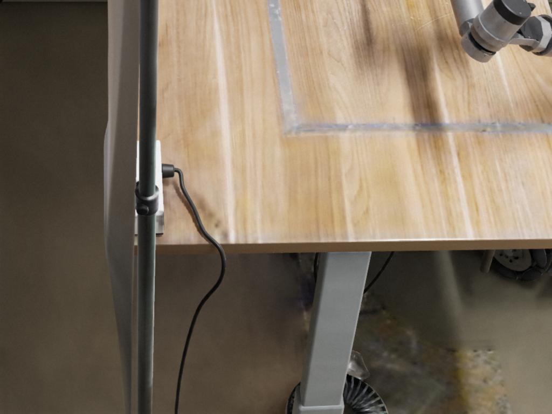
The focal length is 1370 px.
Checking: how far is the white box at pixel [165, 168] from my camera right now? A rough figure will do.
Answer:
6 feet
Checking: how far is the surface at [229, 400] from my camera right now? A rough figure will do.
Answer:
9 feet
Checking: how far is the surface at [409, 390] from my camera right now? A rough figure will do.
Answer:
9 feet
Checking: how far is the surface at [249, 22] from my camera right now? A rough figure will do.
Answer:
7 feet
